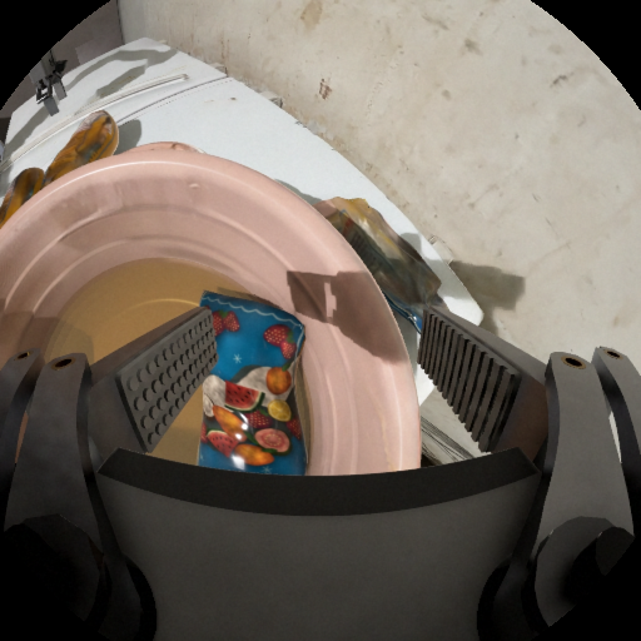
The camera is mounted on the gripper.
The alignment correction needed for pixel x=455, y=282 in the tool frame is 0.220 m right and 0.019 m down.
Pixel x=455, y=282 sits 0.360 m from the gripper's fingertips.
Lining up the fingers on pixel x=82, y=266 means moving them 0.242 m left and 0.033 m up.
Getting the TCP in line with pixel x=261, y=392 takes 0.045 m left and 0.077 m down.
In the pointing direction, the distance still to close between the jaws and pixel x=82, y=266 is 0.096 m.
